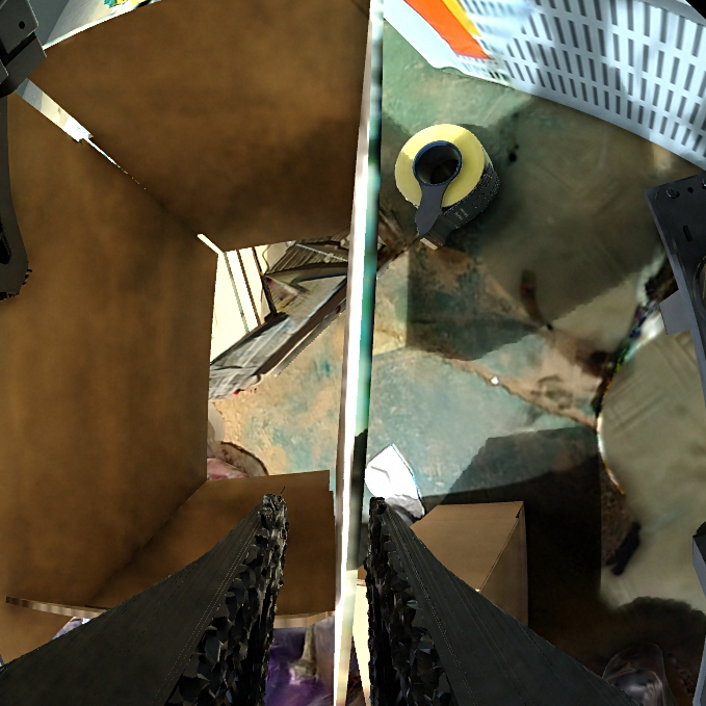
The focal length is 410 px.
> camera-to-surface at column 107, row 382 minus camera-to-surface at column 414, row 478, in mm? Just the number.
-418
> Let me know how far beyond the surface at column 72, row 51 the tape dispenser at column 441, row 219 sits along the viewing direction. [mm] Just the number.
453
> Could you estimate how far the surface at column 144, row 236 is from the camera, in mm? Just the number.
241
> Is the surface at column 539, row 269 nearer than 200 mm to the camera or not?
no
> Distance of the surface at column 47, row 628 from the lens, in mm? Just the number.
124
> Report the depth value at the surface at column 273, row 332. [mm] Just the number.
595
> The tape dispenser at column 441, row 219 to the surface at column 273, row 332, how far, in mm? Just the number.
293
